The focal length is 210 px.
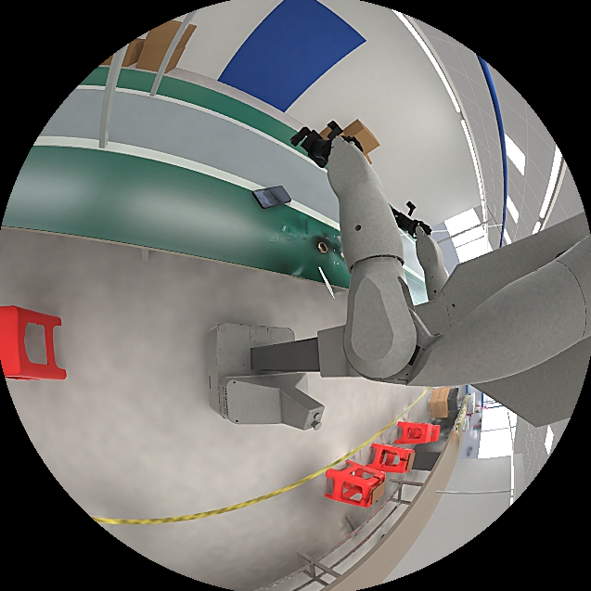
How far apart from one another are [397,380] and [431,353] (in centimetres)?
6.0

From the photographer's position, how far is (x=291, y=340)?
1.256m

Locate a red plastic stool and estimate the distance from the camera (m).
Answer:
(369, 496), 1.006 m

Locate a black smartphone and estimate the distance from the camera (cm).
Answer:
(283, 198), 73.8 cm

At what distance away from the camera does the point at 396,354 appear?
0.224 meters

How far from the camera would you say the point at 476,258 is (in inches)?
12.51

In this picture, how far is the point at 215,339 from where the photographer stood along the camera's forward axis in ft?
3.198

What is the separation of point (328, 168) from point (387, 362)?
1.246ft

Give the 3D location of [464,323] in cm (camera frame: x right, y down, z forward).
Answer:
(19.4, 3.2, 18.2)

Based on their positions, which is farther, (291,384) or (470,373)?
(291,384)

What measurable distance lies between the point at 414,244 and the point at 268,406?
2.160 meters

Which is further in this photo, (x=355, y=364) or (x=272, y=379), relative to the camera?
(x=272, y=379)

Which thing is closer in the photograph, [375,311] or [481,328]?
[481,328]

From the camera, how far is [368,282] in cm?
26.1

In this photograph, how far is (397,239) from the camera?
0.284 meters

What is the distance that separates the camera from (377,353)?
23.3 cm

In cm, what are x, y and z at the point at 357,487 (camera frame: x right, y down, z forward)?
(49.5, 152.6, 109.9)

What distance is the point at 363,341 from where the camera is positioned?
0.249 metres

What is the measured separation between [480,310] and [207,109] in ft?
3.835
